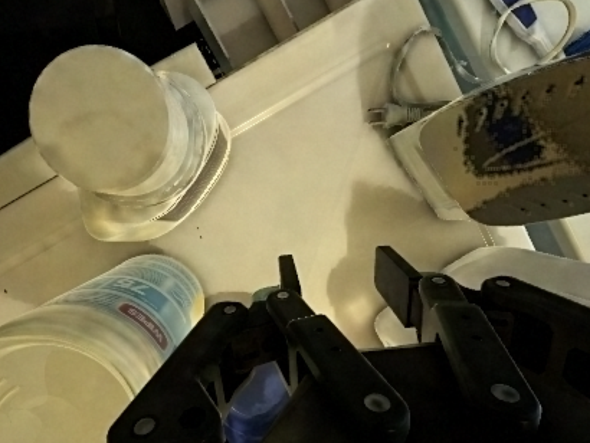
Does the direction the gripper faces take it within 5 centimeters of the spot at (377,166)? Reply YES or NO.
Answer: NO.
Measure how far the clothes iron power cord seen at (435,29) is from the gripper's fingertips.
Answer: It's 33.3 centimeters.
Would moving the gripper 30 centimeters in its pointing direction leave it still before the clothes iron seen at (474,154)? Reply YES or NO.
Answer: NO.
How far does the arm still need to advance before the fingertips are even with the spot at (517,242)?
Answer: Close to 21.1 centimeters.
Relative to the gripper, where exactly is the spot at (354,62): left/right, above/below, ahead/behind?
Answer: 6.7 centimeters to the right, 12.0 centimeters up and 24.9 centimeters forward in the hand's frame.
teleop check: sideways distance from claw to the clothes iron seen at (474,154)?
Answer: Just about 13.5 centimeters to the right.
